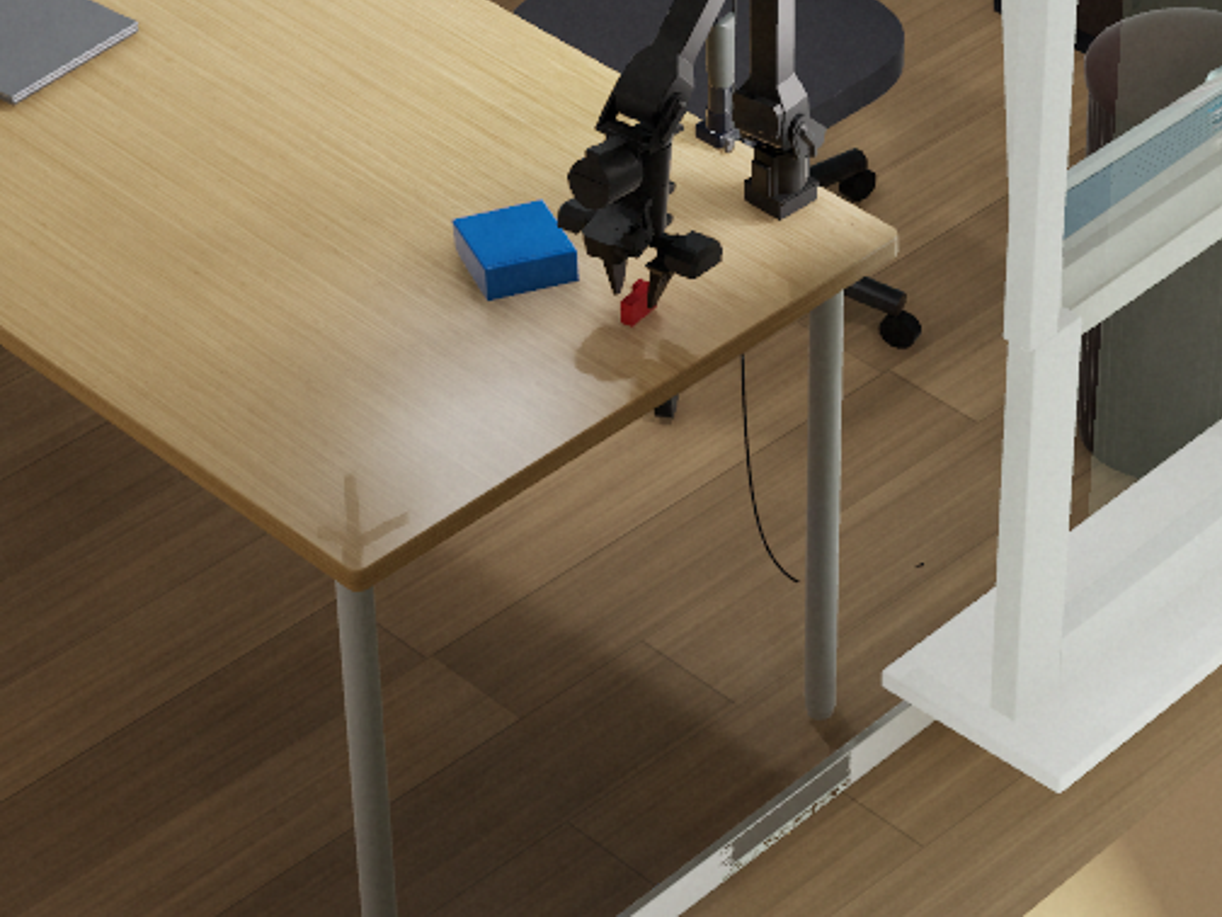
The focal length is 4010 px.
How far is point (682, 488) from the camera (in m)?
5.41
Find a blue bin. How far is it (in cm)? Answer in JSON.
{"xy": [510, 258], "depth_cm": 448.8}
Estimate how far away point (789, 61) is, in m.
4.52
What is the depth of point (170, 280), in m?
4.53
